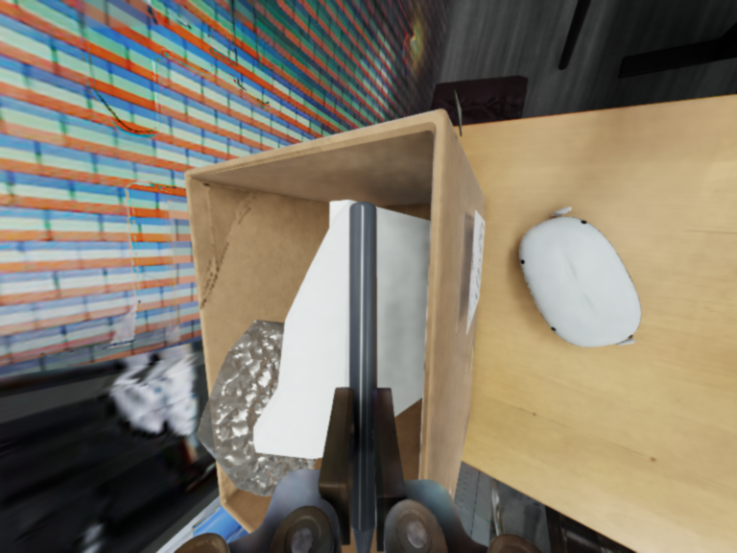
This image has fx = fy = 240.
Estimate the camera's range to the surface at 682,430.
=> 0.304 m
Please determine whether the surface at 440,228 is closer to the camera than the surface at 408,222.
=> yep
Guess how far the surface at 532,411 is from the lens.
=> 0.386 m
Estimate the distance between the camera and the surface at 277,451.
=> 0.189 m
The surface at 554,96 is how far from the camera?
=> 0.977 m
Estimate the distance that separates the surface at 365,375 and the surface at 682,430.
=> 0.486 m
